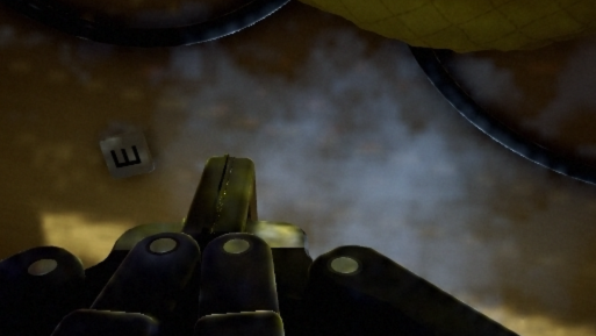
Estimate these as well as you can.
closer one (the spot at <49, 291>, the spot at <72, 92>)	the spot at <49, 291>
camera range to the spot at <123, 80>	24 centimetres
estimated 3D distance, the spot at <72, 92> to the spot at <148, 274>	17 centimetres
